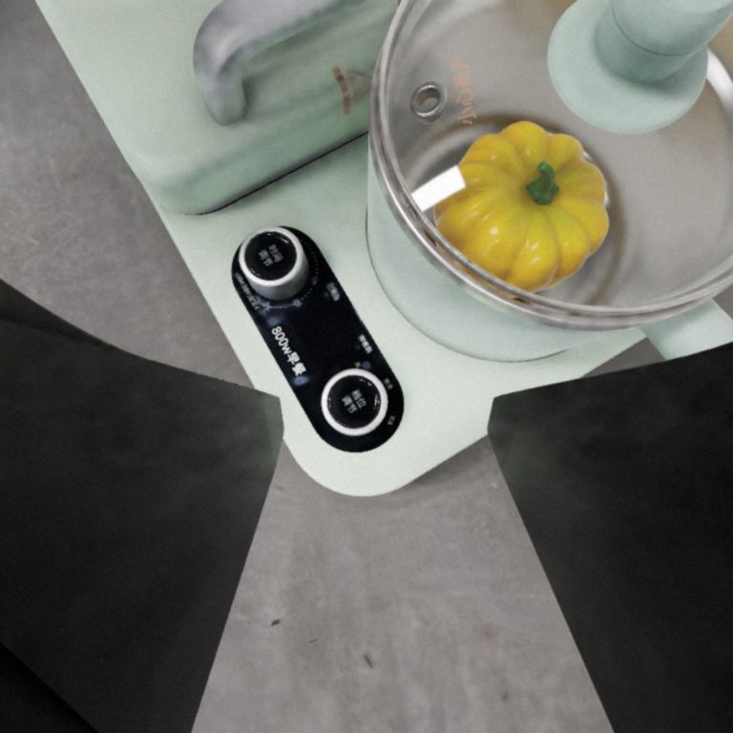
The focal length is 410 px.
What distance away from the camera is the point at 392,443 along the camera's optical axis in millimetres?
217

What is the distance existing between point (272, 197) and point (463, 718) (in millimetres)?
331

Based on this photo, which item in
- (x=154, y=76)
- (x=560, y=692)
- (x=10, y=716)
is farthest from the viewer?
(x=560, y=692)

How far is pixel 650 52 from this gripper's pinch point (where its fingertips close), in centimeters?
12.0

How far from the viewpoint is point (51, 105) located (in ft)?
0.985

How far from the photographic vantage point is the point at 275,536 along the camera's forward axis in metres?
0.262

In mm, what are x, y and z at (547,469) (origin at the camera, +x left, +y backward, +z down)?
(-33, -76, 19)

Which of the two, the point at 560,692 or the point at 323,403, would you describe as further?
the point at 560,692

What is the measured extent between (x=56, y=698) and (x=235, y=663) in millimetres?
272

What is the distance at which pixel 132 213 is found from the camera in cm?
29.0

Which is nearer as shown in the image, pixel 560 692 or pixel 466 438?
pixel 466 438

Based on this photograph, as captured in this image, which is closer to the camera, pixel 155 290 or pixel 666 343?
pixel 666 343

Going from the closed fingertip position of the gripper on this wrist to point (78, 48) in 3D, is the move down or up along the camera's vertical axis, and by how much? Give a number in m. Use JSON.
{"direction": "up", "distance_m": 0.172}

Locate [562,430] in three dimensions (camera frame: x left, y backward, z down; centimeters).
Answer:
(-3.3, -7.0, 1.1)

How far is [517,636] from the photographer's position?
258mm

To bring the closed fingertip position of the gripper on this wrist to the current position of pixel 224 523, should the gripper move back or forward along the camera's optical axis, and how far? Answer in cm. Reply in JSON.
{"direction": "back", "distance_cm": 3.9}

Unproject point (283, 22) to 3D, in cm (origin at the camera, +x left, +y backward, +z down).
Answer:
(3.4, -17.1, -14.3)

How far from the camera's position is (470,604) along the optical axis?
0.852ft

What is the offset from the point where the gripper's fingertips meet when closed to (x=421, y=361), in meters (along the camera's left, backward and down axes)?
(-0.025, -0.116, -0.015)

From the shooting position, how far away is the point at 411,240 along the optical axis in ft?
0.480

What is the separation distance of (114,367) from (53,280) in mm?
314

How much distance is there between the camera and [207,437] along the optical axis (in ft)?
0.200

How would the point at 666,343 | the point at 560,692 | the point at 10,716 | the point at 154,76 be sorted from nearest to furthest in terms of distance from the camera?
1. the point at 10,716
2. the point at 666,343
3. the point at 154,76
4. the point at 560,692

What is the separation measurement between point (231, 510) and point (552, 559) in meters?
0.058

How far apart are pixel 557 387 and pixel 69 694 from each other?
73 millimetres

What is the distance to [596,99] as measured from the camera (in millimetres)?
125

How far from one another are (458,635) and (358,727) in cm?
8.1
